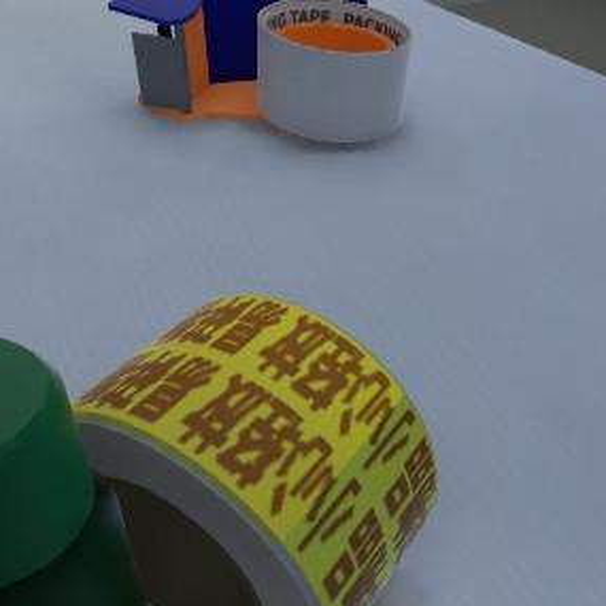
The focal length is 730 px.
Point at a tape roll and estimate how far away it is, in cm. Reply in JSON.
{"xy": [300, 75], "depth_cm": 37.2}
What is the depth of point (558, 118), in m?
0.453
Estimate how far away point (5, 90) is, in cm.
41.3
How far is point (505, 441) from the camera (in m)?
0.244
